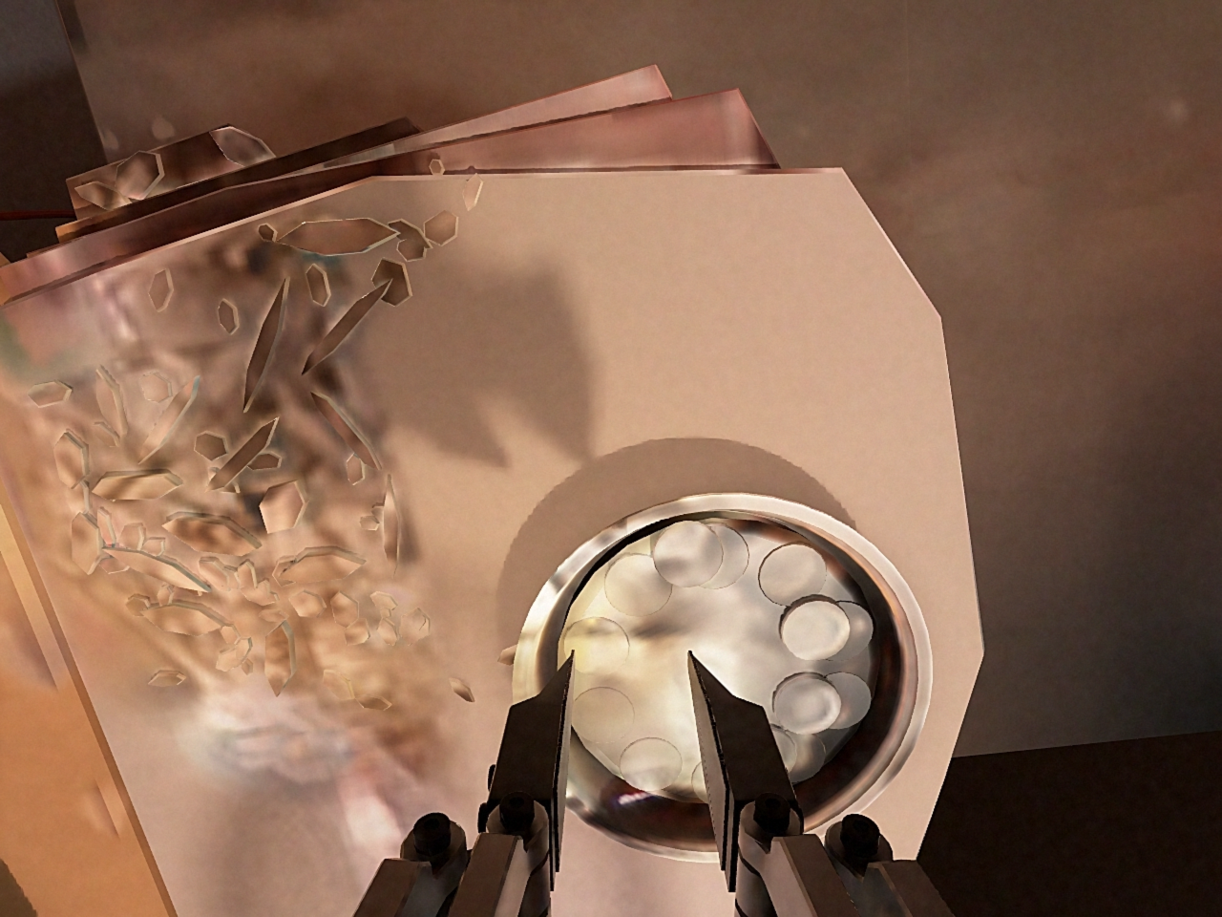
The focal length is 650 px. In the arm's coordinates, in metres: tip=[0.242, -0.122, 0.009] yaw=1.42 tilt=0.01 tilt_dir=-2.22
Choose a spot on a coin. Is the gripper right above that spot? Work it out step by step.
Coin: at (699, 559)
Spot straight below the gripper: (627, 561)
Offset right in the picture ≈ 0.025 m
Offset up in the picture ≈ 0.002 m
Picture right, in the arm's axes = (cos(yaw), sin(yaw)) = (cos(1.42), sin(1.42)) = (0.150, 0.989)
Picture up, in the arm's axes = (-sin(yaw), cos(yaw)) = (-0.989, 0.150)
Move = offset right × picture right + offset up × picture up = 0.025 × (0.150, 0.989) + 0.002 × (-0.989, 0.150) = (0.002, 0.025) m
Goal = tip + move = (0.242, -0.122) + (0.002, 0.025) = (0.244, -0.097) m
Distance to move = √(0.002² + 0.025²) = 0.025 m
Lined up (within 0.02 m)? 0.025 ≥ 0.02, so no
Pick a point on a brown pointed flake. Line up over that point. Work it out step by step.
Brown pointed flake: at (221, 537)
Spot straight below the gripper: (627, 561)
Offset right in the picture ≈ -0.153 m
Offset up in the picture ≈ 0.003 m
Picture right, in the arm's axes = (cos(yaw), sin(yaw)) = (cos(1.42), sin(1.42)) = (0.150, 0.989)
Picture up, in the arm's axes = (-sin(yaw), cos(yaw)) = (-0.989, 0.150)
Move = offset right × picture right + offset up × picture up = -0.153 × (0.150, 0.989) + 0.003 × (-0.989, 0.150) = (-0.026, -0.151) m
Goal = tip + move = (0.242, -0.122) + (-0.026, -0.151) = (0.216, -0.273) m
Distance to move = √((-0.026)² + (-0.151)²) = 0.153 m
Lined up to begin with (within 0.02 m)? 0.153 ≥ 0.02, so no
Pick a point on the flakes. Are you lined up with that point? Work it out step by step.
Flakes: at (84, 541)
Spot straight below the gripper: (627, 561)
Offset right in the picture ≈ -0.206 m
Offset up in the picture ≈ 0.001 m
Picture right, in the arm's axes = (cos(yaw), sin(yaw)) = (cos(1.42), sin(1.42)) = (0.150, 0.989)
Picture up, in the arm's axes = (-sin(yaw), cos(yaw)) = (-0.989, 0.150)
Move = offset right × picture right + offset up × picture up = -0.206 × (0.150, 0.989) + 0.001 × (-0.989, 0.150) = (-0.032, -0.204) m
Goal = tip + move = (0.242, -0.122) + (-0.032, -0.204) = (0.210, -0.326) m
Distance to move = √((-0.032)² + (-0.204)²) = 0.206 m
Lined up (within 0.02 m)? 0.206 ≥ 0.02, so no
